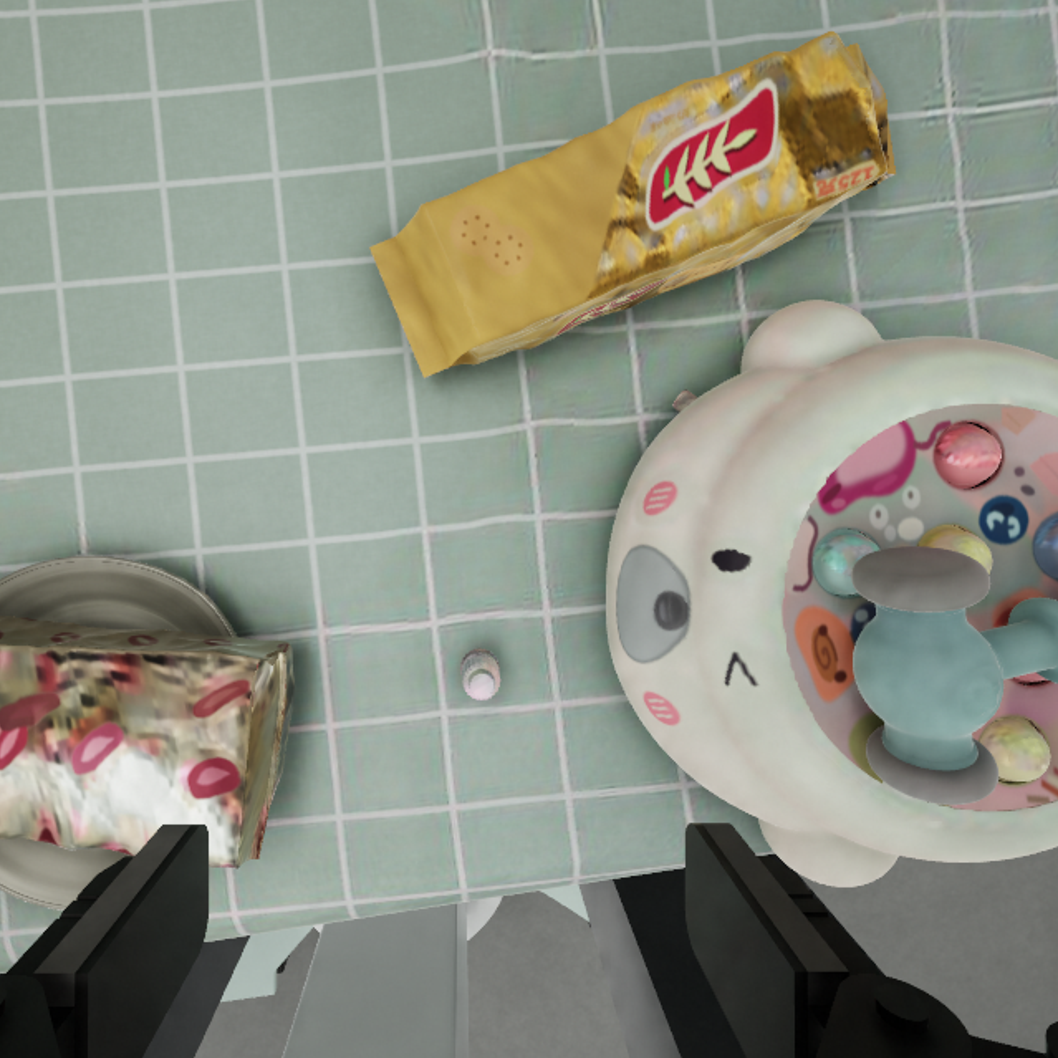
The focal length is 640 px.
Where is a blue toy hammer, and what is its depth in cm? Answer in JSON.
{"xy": [941, 691], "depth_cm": 18.0}
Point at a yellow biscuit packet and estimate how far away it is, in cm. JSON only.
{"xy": [712, 156], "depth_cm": 22.8}
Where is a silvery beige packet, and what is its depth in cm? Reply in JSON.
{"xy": [22, 726], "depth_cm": 22.3}
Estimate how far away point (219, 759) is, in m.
0.223
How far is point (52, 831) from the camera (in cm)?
22.5
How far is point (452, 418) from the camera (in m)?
0.268
